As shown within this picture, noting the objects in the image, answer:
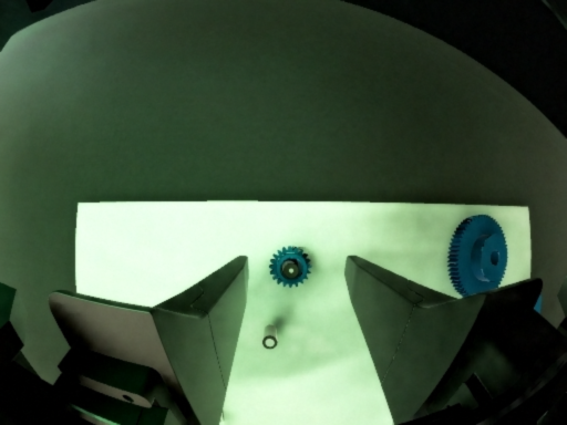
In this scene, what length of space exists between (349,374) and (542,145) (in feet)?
1.087

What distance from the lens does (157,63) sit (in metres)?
0.160

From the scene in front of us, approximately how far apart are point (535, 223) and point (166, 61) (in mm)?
379

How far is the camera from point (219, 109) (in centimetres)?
15.6

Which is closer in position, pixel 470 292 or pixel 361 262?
pixel 361 262

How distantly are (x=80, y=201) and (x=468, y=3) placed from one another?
2.495 feet

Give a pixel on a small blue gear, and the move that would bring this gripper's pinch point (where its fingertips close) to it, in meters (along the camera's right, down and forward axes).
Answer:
(302,270), offset (0.003, 0.004, 0.009)

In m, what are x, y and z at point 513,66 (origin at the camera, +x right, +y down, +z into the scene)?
(0.649, -0.412, 0.387)

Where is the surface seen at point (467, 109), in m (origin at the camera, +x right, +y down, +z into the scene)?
(0.169, -0.095, 0.167)

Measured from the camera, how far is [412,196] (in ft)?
0.502

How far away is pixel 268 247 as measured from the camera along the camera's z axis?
5.45 inches

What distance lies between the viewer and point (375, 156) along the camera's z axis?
155 millimetres

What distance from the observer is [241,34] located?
16.6cm

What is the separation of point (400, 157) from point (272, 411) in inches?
7.58

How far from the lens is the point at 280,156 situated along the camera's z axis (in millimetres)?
152

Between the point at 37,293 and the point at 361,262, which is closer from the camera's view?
the point at 361,262

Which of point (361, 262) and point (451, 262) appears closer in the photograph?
point (361, 262)

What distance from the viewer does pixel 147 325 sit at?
0.032 metres

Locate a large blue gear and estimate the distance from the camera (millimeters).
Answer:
[481, 240], 128 millimeters
